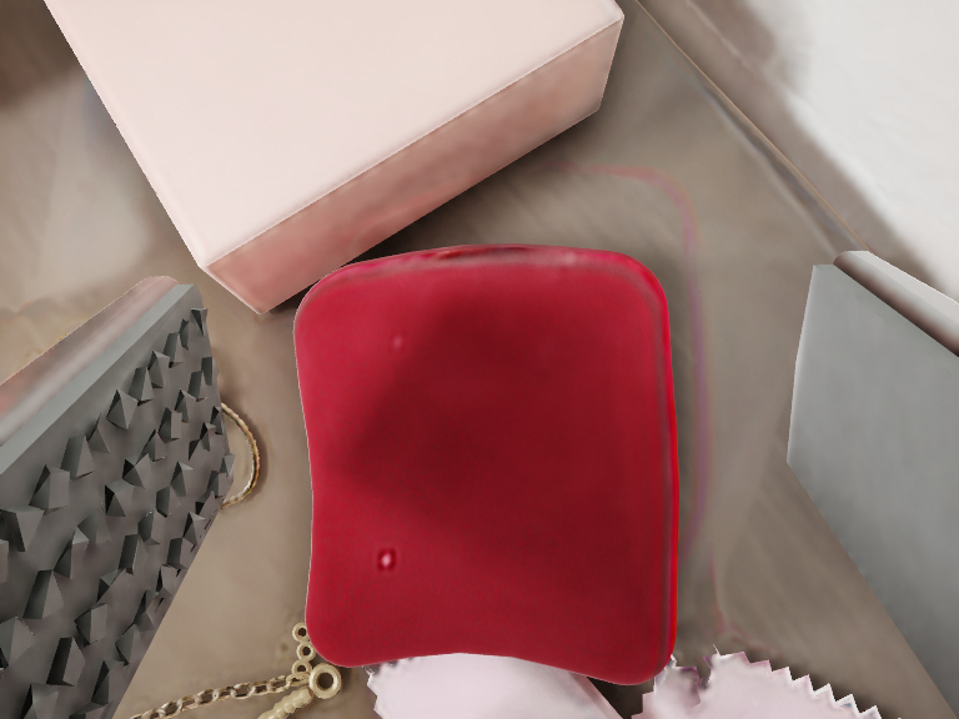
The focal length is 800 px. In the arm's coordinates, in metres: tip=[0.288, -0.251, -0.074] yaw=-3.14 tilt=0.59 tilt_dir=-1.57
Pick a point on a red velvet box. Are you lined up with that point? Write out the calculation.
Red velvet box: pixel (542, 512)
Going straight down, the gripper lands at: (505, 396)
Error right in the picture ≈ 0.004 m
Error up in the picture ≈ -0.015 m
Picture right, in the arm's axes = (cos(yaw), sin(yaw)) = (cos(-3.14), sin(-3.14)) = (-1.000, -0.002)
Picture up, in the arm's axes = (-sin(yaw), cos(yaw)) = (0.002, -1.000)
Move = error right × picture right + error up × picture up = 0.004 × (-1.000, -0.002) + (-0.015) × (0.002, -1.000) = (-0.004, 0.015) m
Target = tip + move = (0.288, -0.251) + (-0.004, 0.015) = (0.284, -0.236) m
Distance to move = √((-0.004)² + 0.015²) = 0.016 m
Lined up (within 0.02 m)? 0.016 < 0.02, so yes
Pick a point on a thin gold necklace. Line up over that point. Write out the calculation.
Thin gold necklace: pixel (234, 418)
Going straight down, the gripper lands at: (505, 396)
Error right in the picture ≈ -0.047 m
Error up in the picture ≈ 0.002 m
Picture right, in the arm's axes = (cos(yaw), sin(yaw)) = (cos(-3.14), sin(-3.14)) = (-1.000, -0.002)
Picture up, in the arm's axes = (-sin(yaw), cos(yaw)) = (0.002, -1.000)
Move = error right × picture right + error up × picture up = -0.047 × (-1.000, -0.002) + 0.002 × (0.002, -1.000) = (0.047, -0.002) m
Target = tip + move = (0.288, -0.251) + (0.047, -0.002) = (0.335, -0.253) m
Distance to move = √(0.047² + (-0.002)²) = 0.047 m
Lined up already (within 0.02 m)? 0.047 ≥ 0.02, so no
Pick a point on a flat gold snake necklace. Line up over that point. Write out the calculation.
Flat gold snake necklace: pixel (305, 690)
Going straight down, the gripper lands at: (505, 396)
Error right in the picture ≈ -0.034 m
Error up in the picture ≈ -0.044 m
Picture right, in the arm's axes = (cos(yaw), sin(yaw)) = (cos(-3.14), sin(-3.14)) = (-1.000, -0.002)
Picture up, in the arm's axes = (-sin(yaw), cos(yaw)) = (0.002, -1.000)
Move = error right × picture right + error up × picture up = -0.034 × (-1.000, -0.002) + (-0.044) × (0.002, -1.000) = (0.034, 0.044) m
Target = tip + move = (0.288, -0.251) + (0.034, 0.044) = (0.322, -0.207) m
Distance to move = √(0.034² + 0.044²) = 0.056 m
Lined up already (within 0.02 m)? 0.056 ≥ 0.02, so no
